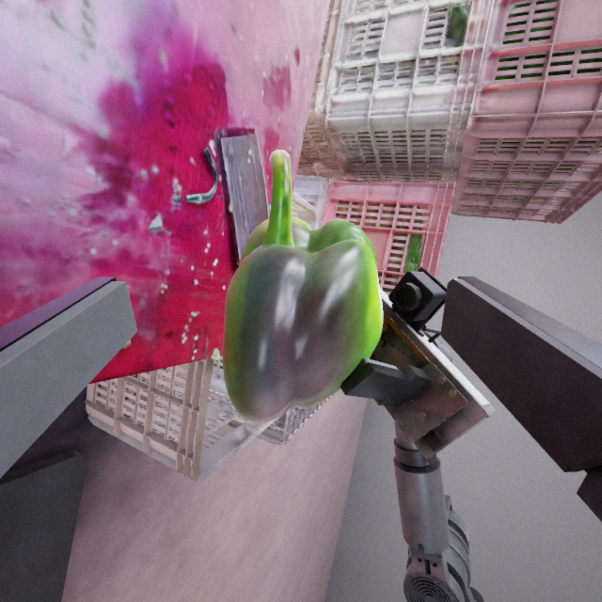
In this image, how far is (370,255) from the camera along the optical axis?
113mm

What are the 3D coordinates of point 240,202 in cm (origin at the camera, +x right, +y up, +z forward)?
(-6.8, 11.0, 34.0)

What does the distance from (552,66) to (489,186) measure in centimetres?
29.9

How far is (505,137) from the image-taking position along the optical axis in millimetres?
559

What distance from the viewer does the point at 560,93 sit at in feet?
1.632

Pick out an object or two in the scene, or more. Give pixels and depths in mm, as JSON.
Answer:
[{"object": "pink crate", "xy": [436, 224], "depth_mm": 671}, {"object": "green bell pepper", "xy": [293, 308], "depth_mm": 92}]

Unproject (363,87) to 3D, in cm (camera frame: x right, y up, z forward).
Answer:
(12.6, 43.2, 61.4)

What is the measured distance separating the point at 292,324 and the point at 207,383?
42.2 cm

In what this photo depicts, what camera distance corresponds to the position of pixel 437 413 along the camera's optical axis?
0.536 ft

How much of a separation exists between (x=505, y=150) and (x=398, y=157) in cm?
23.0

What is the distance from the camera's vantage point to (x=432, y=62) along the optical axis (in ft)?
1.890

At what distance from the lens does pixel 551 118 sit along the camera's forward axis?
511 mm

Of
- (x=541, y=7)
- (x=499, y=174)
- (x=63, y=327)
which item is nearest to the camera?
(x=63, y=327)

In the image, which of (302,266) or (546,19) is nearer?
(302,266)

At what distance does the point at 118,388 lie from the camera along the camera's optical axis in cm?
54.6

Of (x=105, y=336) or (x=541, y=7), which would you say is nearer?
(x=105, y=336)

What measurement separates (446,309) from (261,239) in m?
0.077

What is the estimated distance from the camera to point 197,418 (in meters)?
0.488
